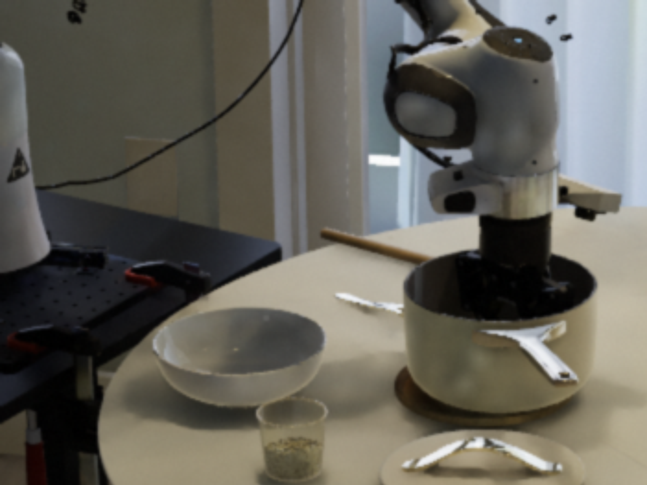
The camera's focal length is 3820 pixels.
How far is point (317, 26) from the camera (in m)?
5.400
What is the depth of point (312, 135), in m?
5.472
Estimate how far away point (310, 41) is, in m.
5.411
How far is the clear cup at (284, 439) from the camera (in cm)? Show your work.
Actual span ≈ 6.1 cm
Edge pixels: (261, 439), (323, 439)
Span in pixels = 323 − 261 = 62 px
Distance = focal length × actual span ÷ span in pixels = 3820 × 6.1 ÷ 62 = 375.8 cm
